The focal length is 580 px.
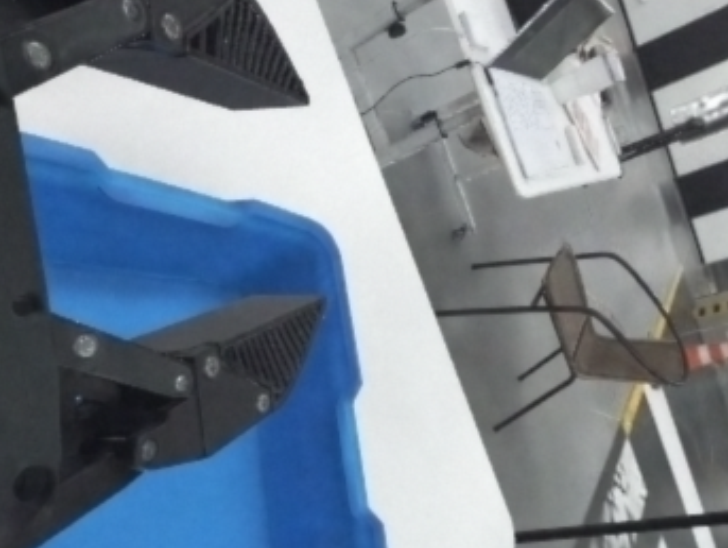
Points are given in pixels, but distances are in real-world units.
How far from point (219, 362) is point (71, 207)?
21.4cm

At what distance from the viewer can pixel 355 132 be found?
2.049 ft

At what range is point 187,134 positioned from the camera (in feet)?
1.498

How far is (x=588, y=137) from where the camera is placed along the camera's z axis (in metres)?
1.701

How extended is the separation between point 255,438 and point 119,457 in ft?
1.004

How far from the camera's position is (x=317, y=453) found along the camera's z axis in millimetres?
391

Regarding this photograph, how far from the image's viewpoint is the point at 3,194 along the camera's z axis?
0.258 ft

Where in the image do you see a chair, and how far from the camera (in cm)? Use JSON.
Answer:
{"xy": [569, 330], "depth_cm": 197.7}

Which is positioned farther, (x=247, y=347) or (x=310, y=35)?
(x=310, y=35)

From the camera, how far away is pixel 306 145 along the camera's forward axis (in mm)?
557

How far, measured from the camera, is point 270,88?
0.167 meters

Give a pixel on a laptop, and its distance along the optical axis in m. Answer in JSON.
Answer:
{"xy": [514, 90], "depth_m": 1.233}

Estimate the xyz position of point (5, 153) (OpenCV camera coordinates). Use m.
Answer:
(-0.040, -0.014, 0.079)

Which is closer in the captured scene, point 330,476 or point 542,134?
point 330,476

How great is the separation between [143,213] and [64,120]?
9.6 cm

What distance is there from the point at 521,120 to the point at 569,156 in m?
0.364

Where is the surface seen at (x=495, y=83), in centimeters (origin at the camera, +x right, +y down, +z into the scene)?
(26.9, -38.0, 115.0)

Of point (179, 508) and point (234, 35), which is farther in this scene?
point (179, 508)

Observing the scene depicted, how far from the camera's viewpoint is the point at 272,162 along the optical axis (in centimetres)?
51.5
